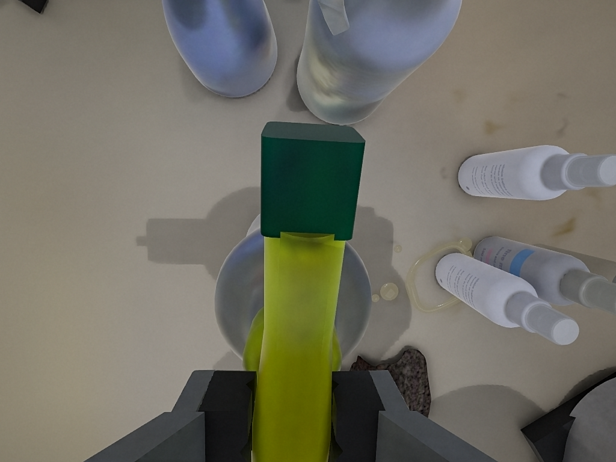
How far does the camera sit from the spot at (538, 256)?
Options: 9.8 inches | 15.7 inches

9.8 inches

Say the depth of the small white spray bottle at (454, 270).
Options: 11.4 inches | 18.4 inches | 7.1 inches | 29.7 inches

11.4 inches

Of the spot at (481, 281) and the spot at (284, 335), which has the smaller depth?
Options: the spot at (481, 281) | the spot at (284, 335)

the spot at (284, 335)

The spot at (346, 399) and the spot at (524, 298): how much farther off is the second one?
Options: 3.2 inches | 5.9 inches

5.9 inches

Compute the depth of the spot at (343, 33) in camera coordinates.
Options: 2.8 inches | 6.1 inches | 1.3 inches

6.1 inches

